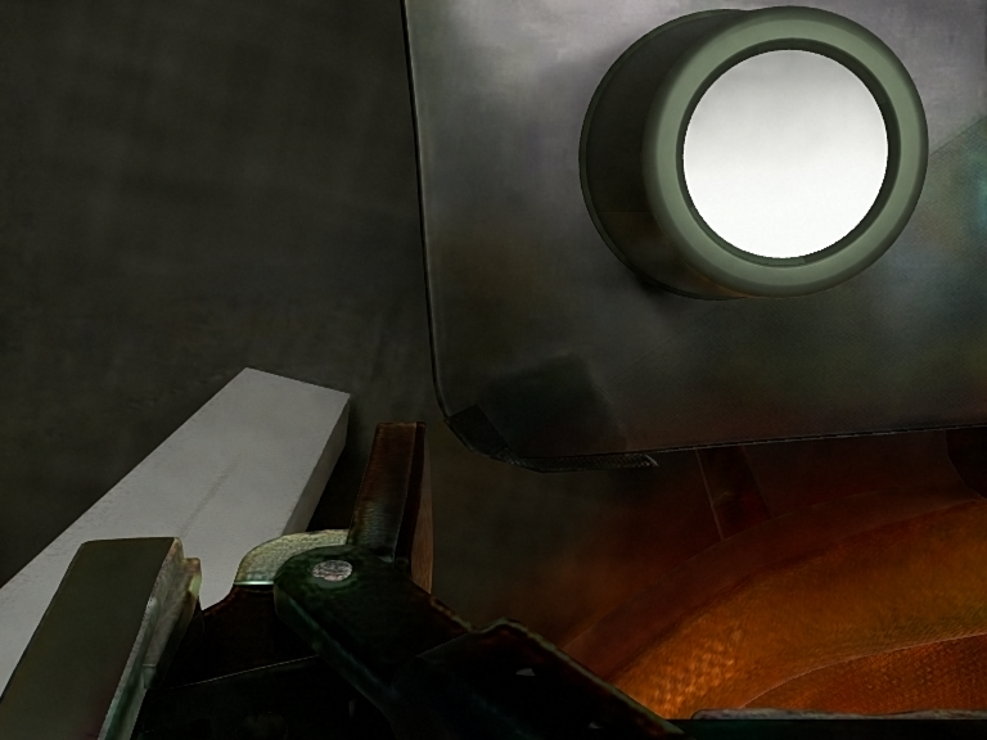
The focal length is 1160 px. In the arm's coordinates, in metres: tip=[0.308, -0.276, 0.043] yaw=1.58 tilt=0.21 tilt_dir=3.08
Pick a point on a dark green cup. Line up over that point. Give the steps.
Dark green cup: pixel (820, 103)
Where the gripper would land: (626, 344)
Gap right in the picture ≈ 0.027 m
Gap up in the picture ≈ 0.054 m
Picture right, in the arm's axes = (cos(yaw), sin(yaw)) = (cos(1.58), sin(1.58)) = (-0.009, 1.000)
Picture up, in the arm's axes = (-sin(yaw), cos(yaw)) = (-1.000, -0.009)
Move = gap right × picture right + gap up × picture up = 0.027 × (-0.009, 1.000) + 0.054 × (-1.000, -0.009) = (-0.054, 0.027) m
Goal = tip + move = (0.308, -0.276) + (-0.054, 0.027) = (0.254, -0.249) m
Distance to move = √((-0.054)² + 0.027²) = 0.060 m
Already lined up (within 0.02 m)? 0.060 ≥ 0.02, so no
